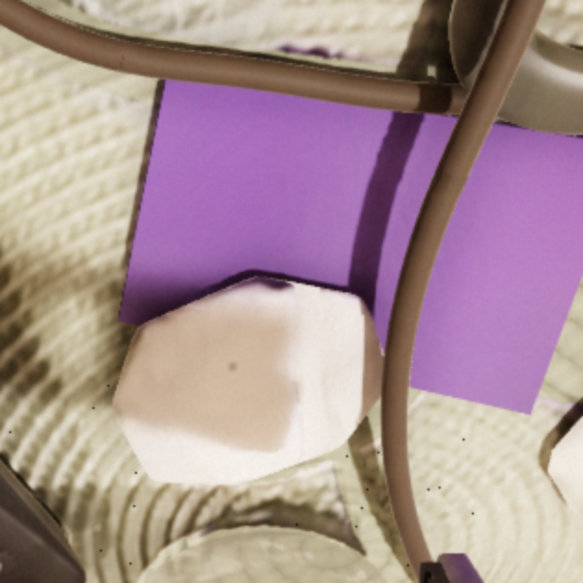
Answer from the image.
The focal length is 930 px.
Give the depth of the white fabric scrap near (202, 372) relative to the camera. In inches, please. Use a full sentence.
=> Along the camera's viewing axis, the white fabric scrap near (202, 372) is 7.4 inches out.
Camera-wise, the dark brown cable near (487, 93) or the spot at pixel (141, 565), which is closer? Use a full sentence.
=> Between the dark brown cable near (487, 93) and the spot at pixel (141, 565), the one closer to the camera is the dark brown cable near (487, 93).
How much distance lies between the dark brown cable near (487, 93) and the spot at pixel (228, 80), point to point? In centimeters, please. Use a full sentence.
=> Measured in 3D, the distance from the dark brown cable near (487, 93) to the spot at pixel (228, 80) is 4.1 centimeters.
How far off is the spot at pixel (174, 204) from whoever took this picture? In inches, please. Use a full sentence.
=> The z-distance from the camera to the spot at pixel (174, 204) is 6.8 inches.
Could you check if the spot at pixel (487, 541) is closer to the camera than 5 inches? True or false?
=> false
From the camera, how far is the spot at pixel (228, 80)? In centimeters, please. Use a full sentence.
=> The spot at pixel (228, 80) sits 15.3 centimeters from the camera.
